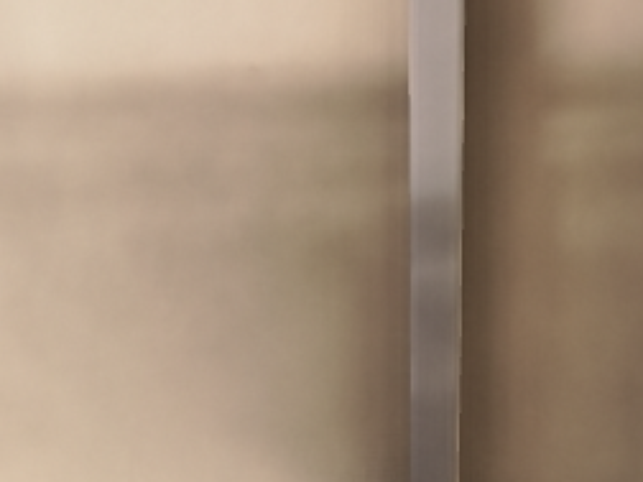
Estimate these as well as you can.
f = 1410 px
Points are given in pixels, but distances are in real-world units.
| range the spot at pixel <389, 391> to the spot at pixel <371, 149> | 33 millimetres. |
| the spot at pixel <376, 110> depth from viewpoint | 169 millimetres. |
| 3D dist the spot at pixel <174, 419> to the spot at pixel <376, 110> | 49 millimetres. |
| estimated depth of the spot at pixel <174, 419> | 186 millimetres. |
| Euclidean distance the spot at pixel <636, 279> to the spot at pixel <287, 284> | 44 millimetres. |
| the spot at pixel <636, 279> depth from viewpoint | 174 millimetres. |
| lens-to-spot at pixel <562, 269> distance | 174 millimetres. |
